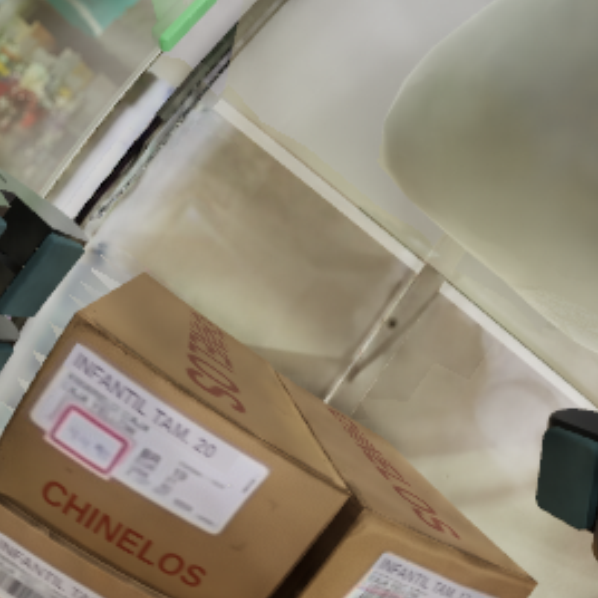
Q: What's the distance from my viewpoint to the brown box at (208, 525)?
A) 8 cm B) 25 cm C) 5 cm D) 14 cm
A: D
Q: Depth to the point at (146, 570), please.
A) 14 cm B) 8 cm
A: A
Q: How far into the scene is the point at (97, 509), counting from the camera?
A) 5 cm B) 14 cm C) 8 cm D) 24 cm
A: B
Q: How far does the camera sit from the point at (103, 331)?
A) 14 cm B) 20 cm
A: A
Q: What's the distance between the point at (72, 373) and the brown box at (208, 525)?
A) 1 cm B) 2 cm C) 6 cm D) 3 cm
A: C
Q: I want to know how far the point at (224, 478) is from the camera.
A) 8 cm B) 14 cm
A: B
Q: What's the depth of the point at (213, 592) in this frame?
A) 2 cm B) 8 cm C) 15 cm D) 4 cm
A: C
